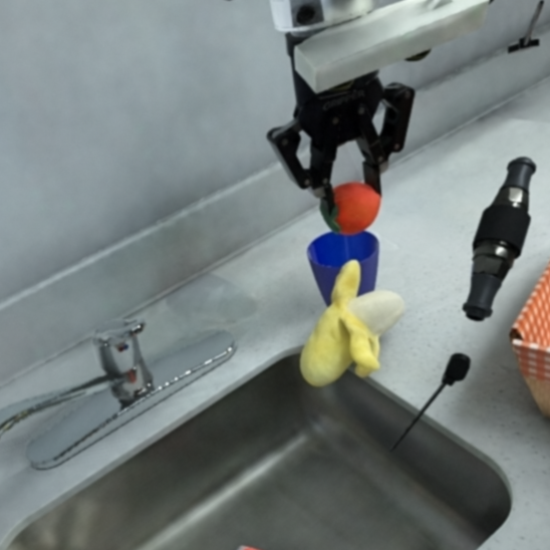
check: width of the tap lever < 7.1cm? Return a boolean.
true
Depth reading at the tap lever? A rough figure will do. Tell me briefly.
Looks like 50cm.
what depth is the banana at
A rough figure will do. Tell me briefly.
Approximately 52cm.
